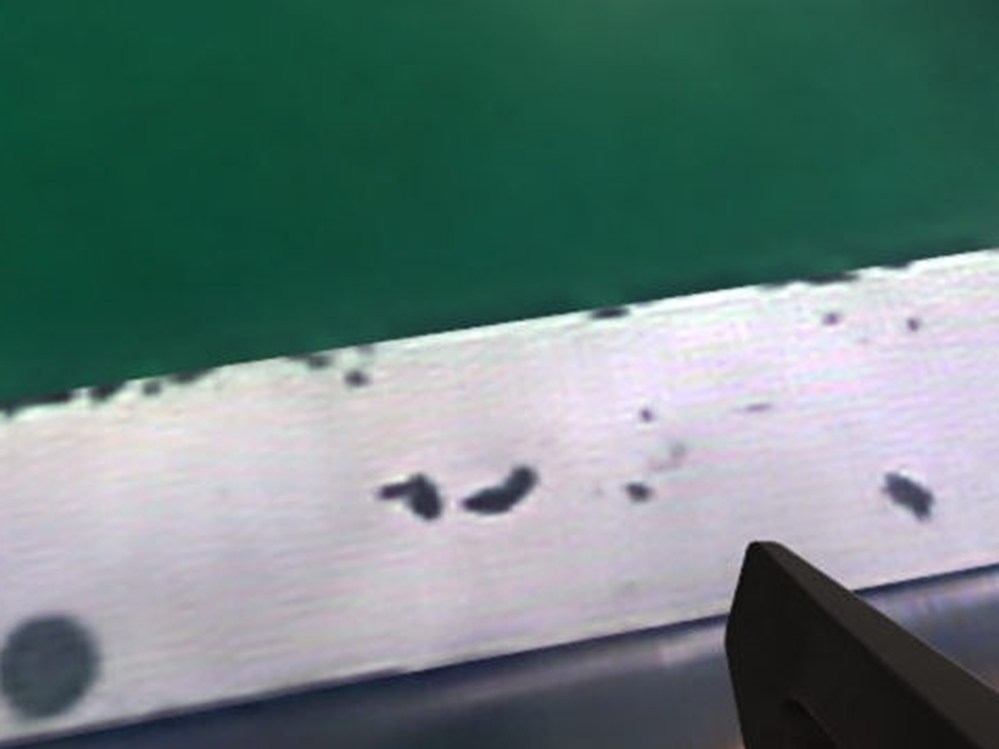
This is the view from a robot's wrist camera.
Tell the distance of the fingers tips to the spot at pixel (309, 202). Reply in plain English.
The gap between the jaw tips and the spot at pixel (309, 202) is about 8.7 cm.
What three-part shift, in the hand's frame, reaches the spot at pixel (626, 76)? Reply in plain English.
The TCP reaches the spot at pixel (626, 76) after a tool-frame translation of 4.9 cm right, 2.0 cm up and 10.8 cm forward.
